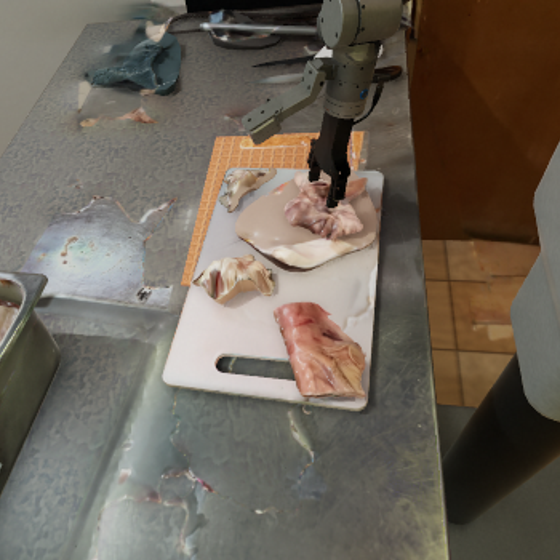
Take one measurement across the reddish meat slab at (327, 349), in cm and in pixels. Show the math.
Physical size ≈ 9.4 cm
Endpoints: (289, 362), (353, 341)
Size in the image = sqrt((353 - 289)^2 + (362 - 341)^2) = 67 px
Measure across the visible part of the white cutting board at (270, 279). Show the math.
Physical size ≈ 28.7 cm
Endpoints: (195, 270), (375, 292)
Size in the image = sqrt((375 - 195)^2 + (292 - 270)^2) = 181 px
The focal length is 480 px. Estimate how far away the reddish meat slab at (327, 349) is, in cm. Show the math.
Depth = focal length * physical size / size in the image = 480 * 9.4 / 67 = 67.3 cm
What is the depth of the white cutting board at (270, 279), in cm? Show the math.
Depth = focal length * physical size / size in the image = 480 * 28.7 / 181 = 76.1 cm
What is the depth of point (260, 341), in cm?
69.6
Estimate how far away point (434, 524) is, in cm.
54.1
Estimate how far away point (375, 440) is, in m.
0.603
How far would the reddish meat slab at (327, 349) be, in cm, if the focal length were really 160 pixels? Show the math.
Depth = focal length * physical size / size in the image = 160 * 9.4 / 67 = 22.4 cm
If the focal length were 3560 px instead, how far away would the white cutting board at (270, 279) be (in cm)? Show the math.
Depth = focal length * physical size / size in the image = 3560 * 28.7 / 181 = 564.5 cm
